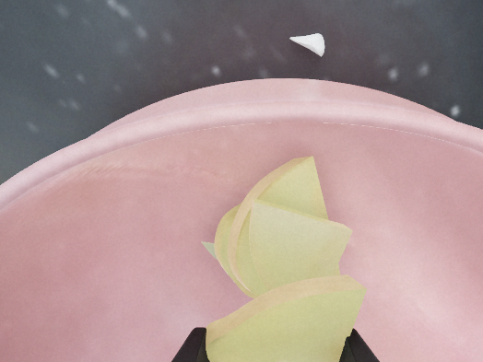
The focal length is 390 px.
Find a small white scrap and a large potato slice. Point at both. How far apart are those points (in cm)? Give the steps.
Small white scrap: at (318, 45), depth ≈ 10.9 cm
Large potato slice: at (289, 340), depth ≈ 9.9 cm
Difference in the image plane ≈ 8.0 cm
Depth difference = 10.9 - 9.9 = 1.0 cm
Straight-line distance = sqrt(difference in the image plane^2 + depth difference^2) = sqrt(8.0^2 + 1.0^2) = 8.1 cm
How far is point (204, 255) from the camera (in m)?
0.15
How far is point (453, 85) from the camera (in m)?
0.12
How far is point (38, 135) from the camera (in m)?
0.13
